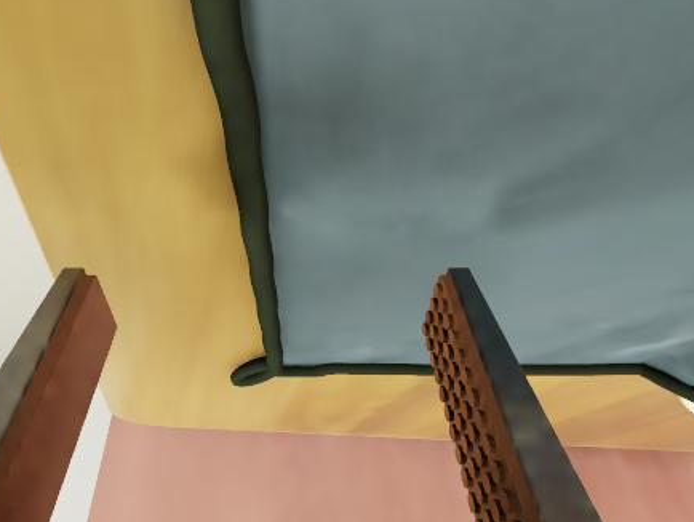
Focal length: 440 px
Prompt: Who's farther from the camera here, the spot at pixel 295,231 or the spot at pixel 499,111?
Response: the spot at pixel 295,231

Prompt: whether the spot at pixel 381,240 is farther from the viewer than the spot at pixel 528,317
Yes or no?
Response: no

Prompt: Check which of the spot at pixel 303,135 and the spot at pixel 79,12 is farther from the camera.
Response: the spot at pixel 303,135

Prompt: Estimate the distance between the camera and the spot at pixel 547,473. Answer in mm.
Response: 77 millimetres

